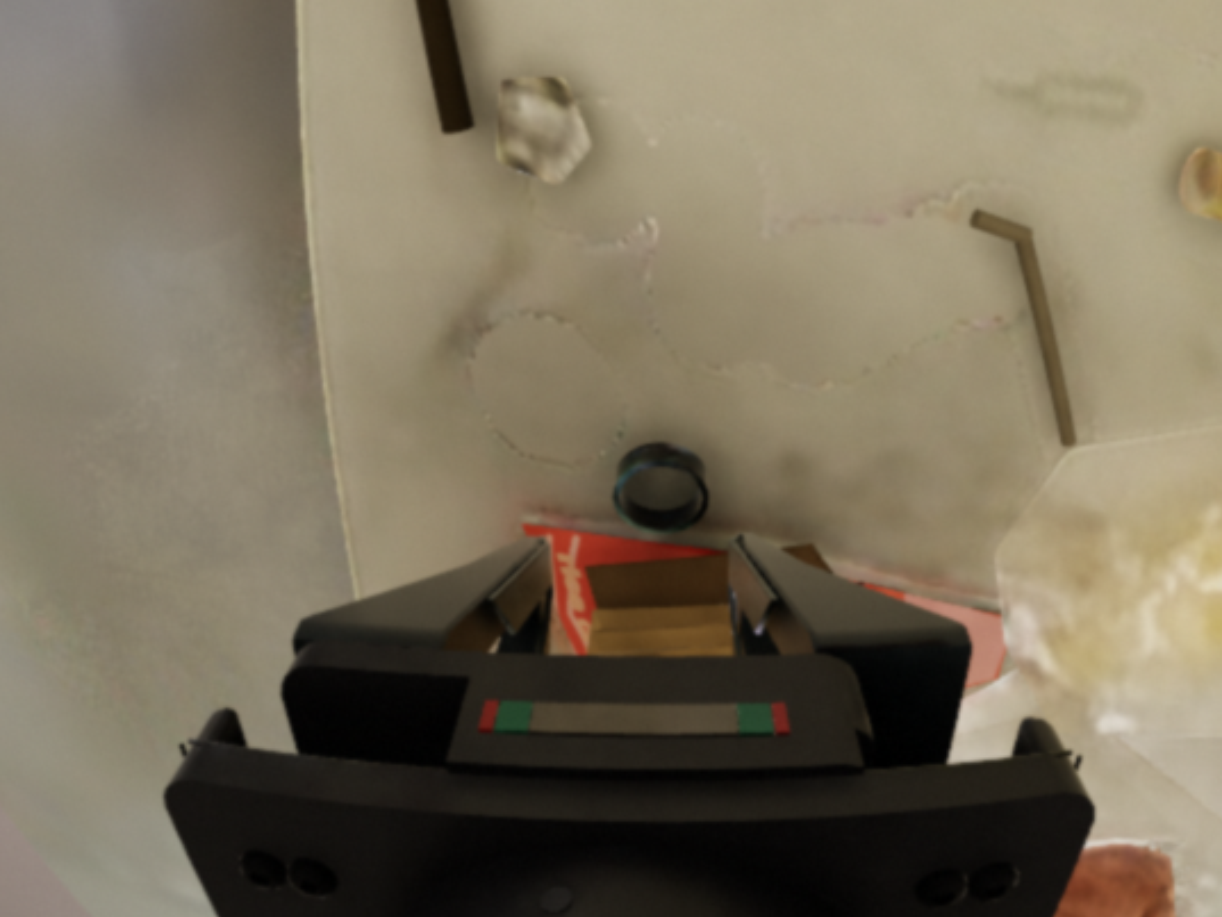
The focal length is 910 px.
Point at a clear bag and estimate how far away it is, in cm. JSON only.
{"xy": [1200, 563], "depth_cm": 19.9}
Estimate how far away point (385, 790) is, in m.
0.08
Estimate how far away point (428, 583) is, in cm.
13.3
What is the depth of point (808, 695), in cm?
9.6
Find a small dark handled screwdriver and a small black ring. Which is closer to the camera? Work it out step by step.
Small dark handled screwdriver: pixel (435, 30), depth ≈ 15.2 cm
Small black ring: pixel (670, 458), depth ≈ 19.8 cm
Depths: 15.2 < 19.8
Closer: small dark handled screwdriver
